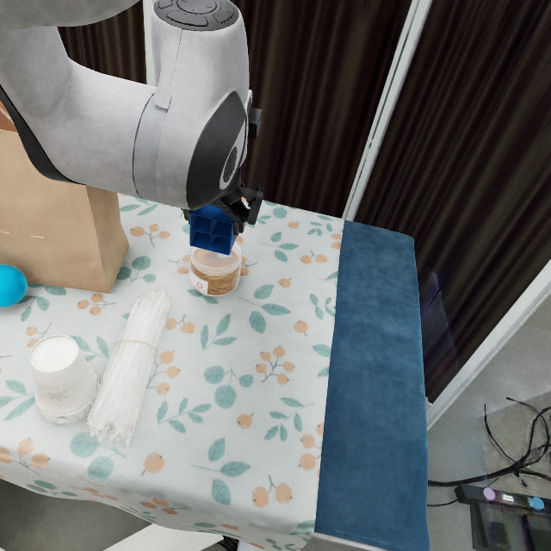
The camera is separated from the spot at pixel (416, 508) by 22.1 inches.
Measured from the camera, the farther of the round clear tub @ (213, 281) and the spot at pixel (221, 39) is the round clear tub @ (213, 281).
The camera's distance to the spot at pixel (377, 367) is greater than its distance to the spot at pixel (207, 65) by 13.3 inches.
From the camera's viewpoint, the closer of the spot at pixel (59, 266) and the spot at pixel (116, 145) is the spot at pixel (116, 145).
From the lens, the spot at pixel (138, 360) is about 23.9 inches away.
